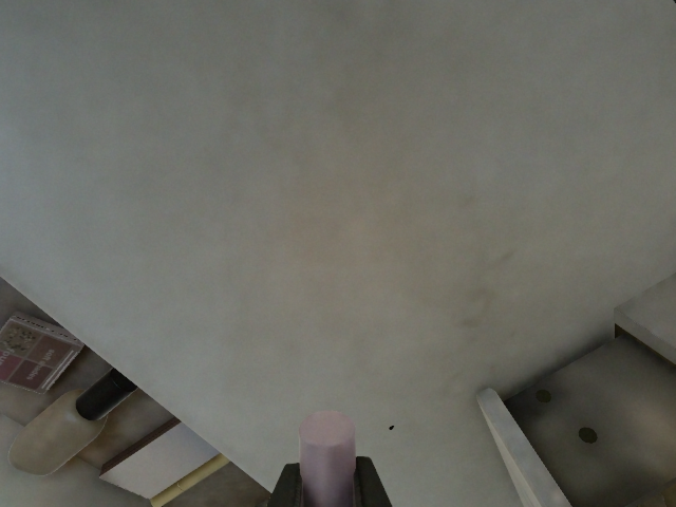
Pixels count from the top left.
What's the camera depth reading for the slim yellow-gold tube at x=203, y=472? Measure in metres. Number only. Answer: 0.392
If I'm looking through this camera, how far away is the beige foundation bottle at x=62, y=437? Measure in metres. Number only. Answer: 0.291
Determine whether the flat rectangular box at x=165, y=455 is located at a distance greater than 0.2 m from the camera. Answer yes or no. Answer: yes
the depth at the spot at x=391, y=271? Measure in metres. Number only. Answer: 0.190
